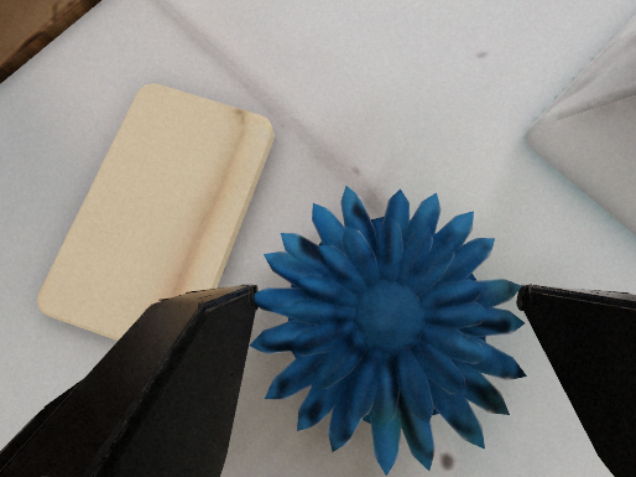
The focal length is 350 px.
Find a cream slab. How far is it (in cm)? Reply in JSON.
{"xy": [180, 151], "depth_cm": 12.9}
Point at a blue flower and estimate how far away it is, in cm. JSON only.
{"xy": [413, 316], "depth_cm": 7.1}
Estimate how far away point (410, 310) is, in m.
0.071
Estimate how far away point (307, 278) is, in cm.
7.5
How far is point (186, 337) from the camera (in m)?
0.043
